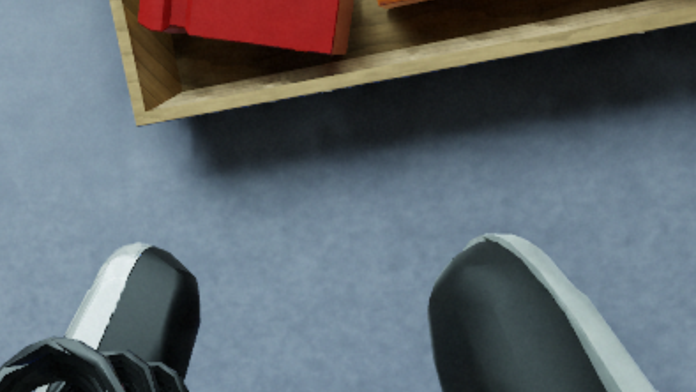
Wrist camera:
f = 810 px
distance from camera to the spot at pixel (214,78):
7.7 inches
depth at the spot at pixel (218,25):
6.8 inches
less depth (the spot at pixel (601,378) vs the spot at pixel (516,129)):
The spot at pixel (601,378)
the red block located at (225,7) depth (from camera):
6.8 inches
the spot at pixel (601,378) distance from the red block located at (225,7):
4.1 inches
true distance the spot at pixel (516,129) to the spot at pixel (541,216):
0.8 inches
